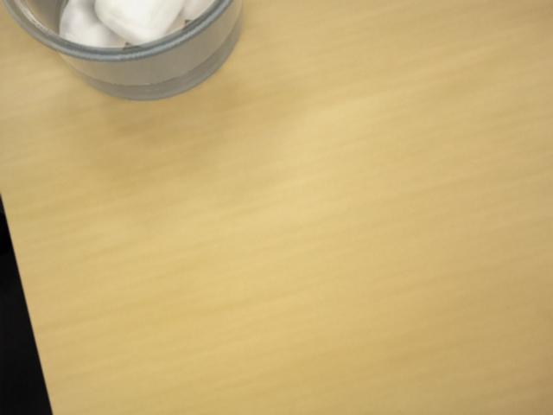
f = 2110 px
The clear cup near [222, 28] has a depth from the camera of 76.4 cm.
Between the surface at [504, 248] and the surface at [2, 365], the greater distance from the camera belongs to the surface at [2, 365].
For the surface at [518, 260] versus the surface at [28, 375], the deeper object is the surface at [28, 375].
